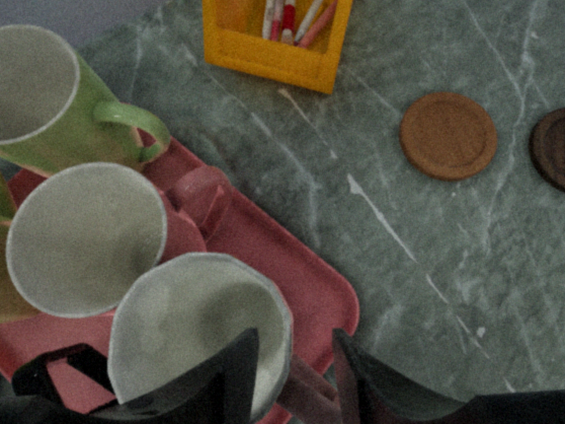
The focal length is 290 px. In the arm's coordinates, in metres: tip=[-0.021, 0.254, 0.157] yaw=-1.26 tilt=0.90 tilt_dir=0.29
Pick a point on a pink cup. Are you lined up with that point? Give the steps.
Pink cup: at (76, 267)
Where the gripper would land if it went straight down: (298, 315)
Error right in the picture: about -0.142 m
Error up in the picture: about 0.039 m
Picture right, in the arm's axes = (cos(yaw), sin(yaw)) = (cos(-1.26), sin(-1.26)) = (0.306, -0.952)
Picture up, in the arm's axes = (-sin(yaw), cos(yaw)) = (0.952, 0.306)
Move = error right * picture right + error up * picture up = -0.142 * (0.306, -0.952) + 0.039 * (0.952, 0.306) = (-0.006, 0.147) m
Target = tip + move = (-0.021, 0.254) + (-0.006, 0.147) = (-0.027, 0.401) m
Length of the move = sqrt((-0.006)^2 + 0.147^2) = 0.147 m
Lined up (within 0.02 m)? 0.147 >= 0.02, so no
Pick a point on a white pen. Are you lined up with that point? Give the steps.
White pen: at (307, 20)
Where the gripper would land if it went straight down: (298, 315)
Error right in the picture: about 0.022 m
Error up in the picture: about 0.291 m
Picture right, in the arm's axes = (cos(yaw), sin(yaw)) = (cos(-1.26), sin(-1.26)) = (0.306, -0.952)
Picture up, in the arm's axes = (-sin(yaw), cos(yaw)) = (0.952, 0.306)
Move = error right * picture right + error up * picture up = 0.022 * (0.306, -0.952) + 0.291 * (0.952, 0.306) = (0.284, 0.068) m
Target = tip + move = (-0.021, 0.254) + (0.284, 0.068) = (0.263, 0.322) m
Length of the move = sqrt(0.284^2 + 0.068^2) = 0.292 m
Lined up (within 0.02 m)? 0.292 >= 0.02, so no
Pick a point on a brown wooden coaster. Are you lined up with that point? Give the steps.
Brown wooden coaster: at (440, 145)
Where the gripper would land if it went straight down: (298, 315)
Error right in the picture: about 0.141 m
Error up in the picture: about 0.147 m
Picture right, in the arm's axes = (cos(yaw), sin(yaw)) = (cos(-1.26), sin(-1.26)) = (0.306, -0.952)
Picture up, in the arm's axes = (-sin(yaw), cos(yaw)) = (0.952, 0.306)
Move = error right * picture right + error up * picture up = 0.141 * (0.306, -0.952) + 0.147 * (0.952, 0.306) = (0.183, -0.089) m
Target = tip + move = (-0.021, 0.254) + (0.183, -0.089) = (0.162, 0.165) m
Length of the move = sqrt(0.183^2 + (-0.089)^2) = 0.203 m
Lined up (within 0.02 m)? 0.203 >= 0.02, so no
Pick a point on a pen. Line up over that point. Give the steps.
Pen: at (274, 26)
Where the gripper would land if it went straight down: (298, 315)
Error right in the picture: about -0.012 m
Error up in the picture: about 0.281 m
Picture right, in the arm's axes = (cos(yaw), sin(yaw)) = (cos(-1.26), sin(-1.26)) = (0.306, -0.952)
Picture up, in the arm's axes = (-sin(yaw), cos(yaw)) = (0.952, 0.306)
Move = error right * picture right + error up * picture up = -0.012 * (0.306, -0.952) + 0.281 * (0.952, 0.306) = (0.264, 0.097) m
Target = tip + move = (-0.021, 0.254) + (0.264, 0.097) = (0.243, 0.351) m
Length of the move = sqrt(0.264^2 + 0.097^2) = 0.281 m
Already lined up (within 0.02 m)? 0.281 >= 0.02, so no
